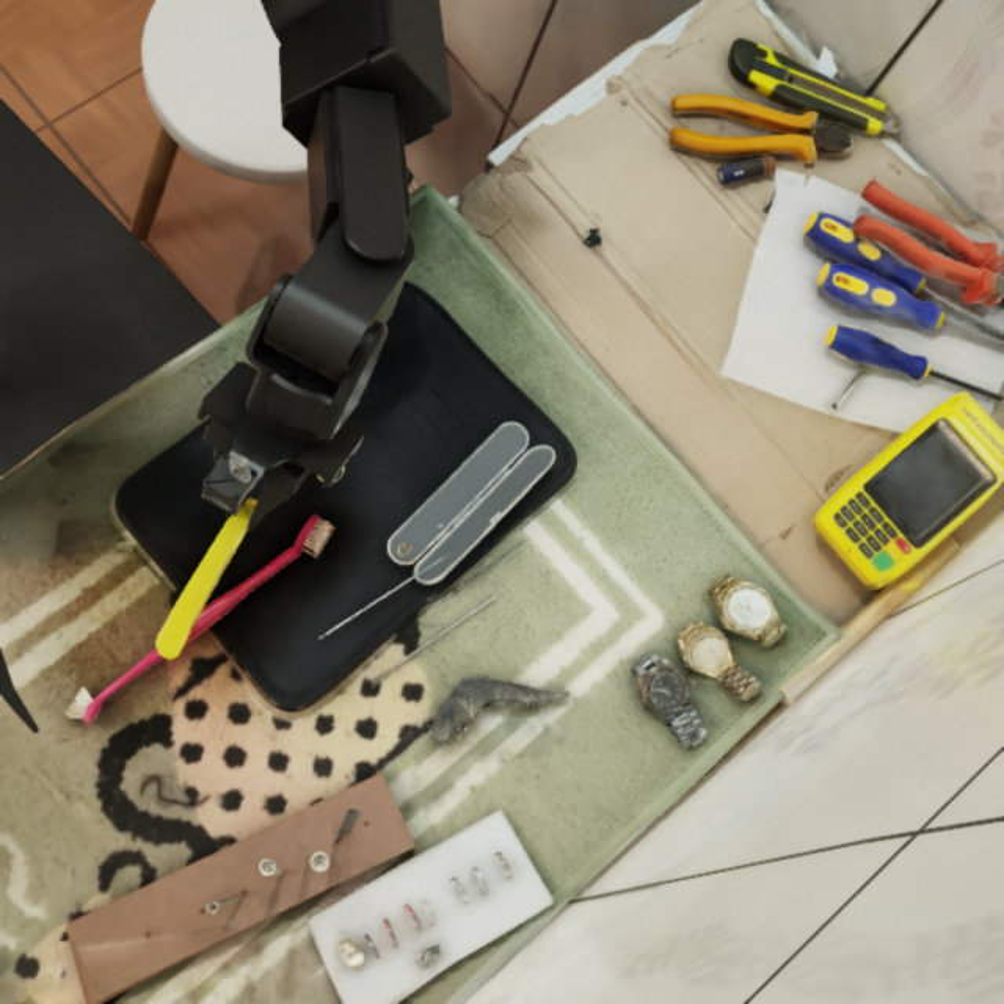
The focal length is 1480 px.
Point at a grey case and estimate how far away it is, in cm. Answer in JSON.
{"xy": [460, 498], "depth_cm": 114.8}
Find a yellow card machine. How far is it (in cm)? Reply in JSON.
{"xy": [893, 505], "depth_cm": 116.5}
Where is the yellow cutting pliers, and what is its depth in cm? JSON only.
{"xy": [813, 145], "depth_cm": 126.8}
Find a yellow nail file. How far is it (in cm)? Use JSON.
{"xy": [179, 622], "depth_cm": 103.1}
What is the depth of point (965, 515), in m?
1.165
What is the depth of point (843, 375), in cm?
123.0
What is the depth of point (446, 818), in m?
1.087
